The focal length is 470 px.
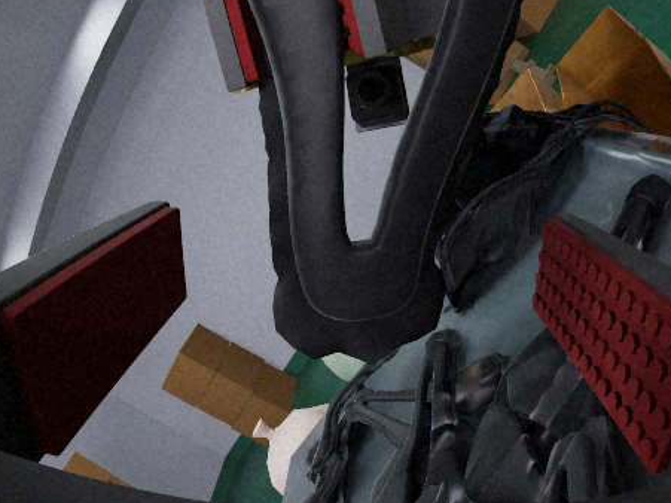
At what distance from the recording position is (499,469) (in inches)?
12.15

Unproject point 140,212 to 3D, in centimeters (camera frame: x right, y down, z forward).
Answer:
(-3.9, -0.8, 8.9)

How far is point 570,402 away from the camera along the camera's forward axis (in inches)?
11.07

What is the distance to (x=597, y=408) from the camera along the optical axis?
0.865 feet

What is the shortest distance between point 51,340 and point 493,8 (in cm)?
10.2

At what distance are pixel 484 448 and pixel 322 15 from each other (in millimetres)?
339

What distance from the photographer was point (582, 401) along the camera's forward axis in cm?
27.5

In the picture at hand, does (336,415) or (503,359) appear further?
(336,415)

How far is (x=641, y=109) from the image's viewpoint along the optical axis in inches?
52.53

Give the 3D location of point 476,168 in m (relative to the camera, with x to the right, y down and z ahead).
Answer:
(0.189, -0.109, 0.605)

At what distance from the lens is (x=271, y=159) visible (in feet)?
0.370

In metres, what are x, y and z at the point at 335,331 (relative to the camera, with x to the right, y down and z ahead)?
(0.000, 0.022, 0.130)

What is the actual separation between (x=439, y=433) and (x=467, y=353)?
0.155m

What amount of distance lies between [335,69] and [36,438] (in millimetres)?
89

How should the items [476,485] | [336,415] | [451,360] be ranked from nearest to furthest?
[476,485] → [451,360] → [336,415]

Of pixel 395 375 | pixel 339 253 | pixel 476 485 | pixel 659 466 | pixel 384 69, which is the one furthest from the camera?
pixel 395 375

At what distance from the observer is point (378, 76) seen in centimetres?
19.7

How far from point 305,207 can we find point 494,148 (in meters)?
0.552

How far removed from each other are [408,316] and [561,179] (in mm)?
474

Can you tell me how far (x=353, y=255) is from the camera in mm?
110

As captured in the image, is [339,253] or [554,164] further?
[554,164]

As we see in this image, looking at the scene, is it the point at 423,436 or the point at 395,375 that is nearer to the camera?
the point at 423,436

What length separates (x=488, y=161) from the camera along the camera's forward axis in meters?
0.600
